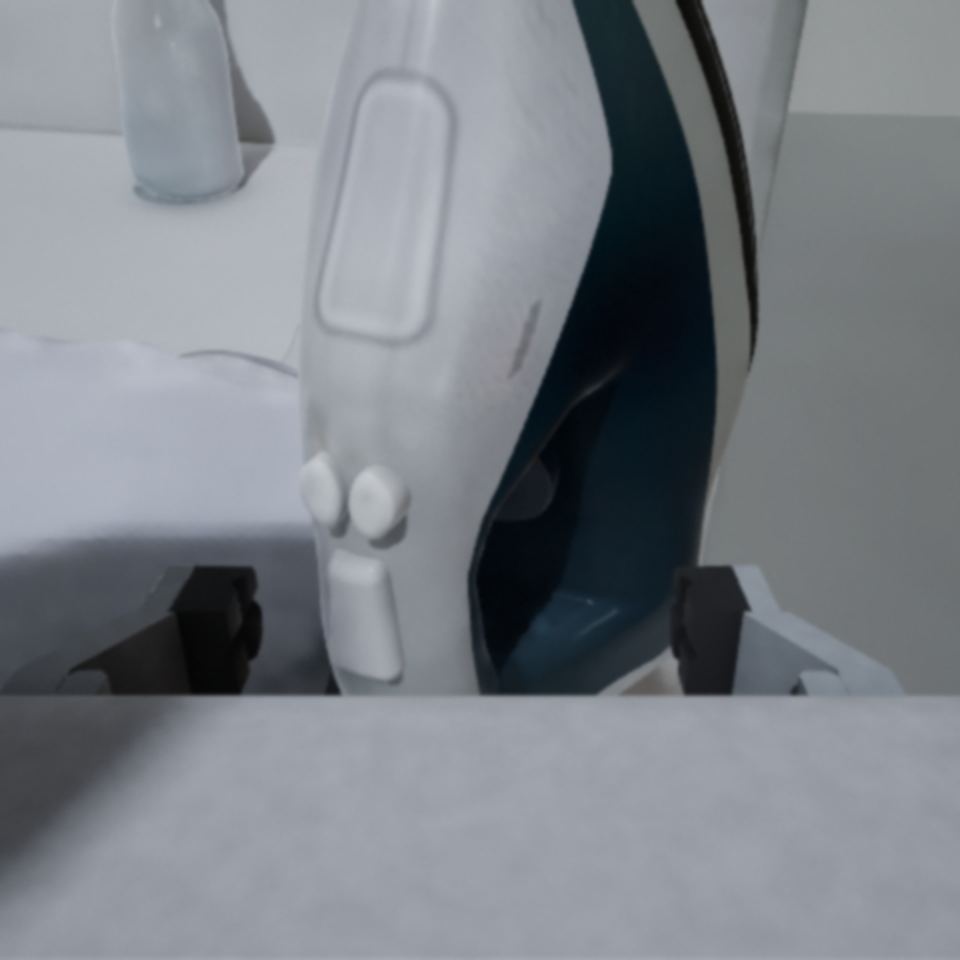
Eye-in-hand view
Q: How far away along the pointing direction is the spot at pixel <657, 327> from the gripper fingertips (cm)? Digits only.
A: 3.6
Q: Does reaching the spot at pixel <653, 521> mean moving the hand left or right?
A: right
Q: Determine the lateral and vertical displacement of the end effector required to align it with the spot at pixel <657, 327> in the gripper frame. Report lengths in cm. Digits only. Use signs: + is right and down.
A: [+3.8, -4.1]
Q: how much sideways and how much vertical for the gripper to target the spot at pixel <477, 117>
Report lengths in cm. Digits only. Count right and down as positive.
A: [+0.3, -8.2]
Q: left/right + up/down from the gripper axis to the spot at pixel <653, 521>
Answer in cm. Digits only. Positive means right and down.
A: [+4.4, +1.5]
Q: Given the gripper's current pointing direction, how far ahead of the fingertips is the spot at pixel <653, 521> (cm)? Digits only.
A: 5.5
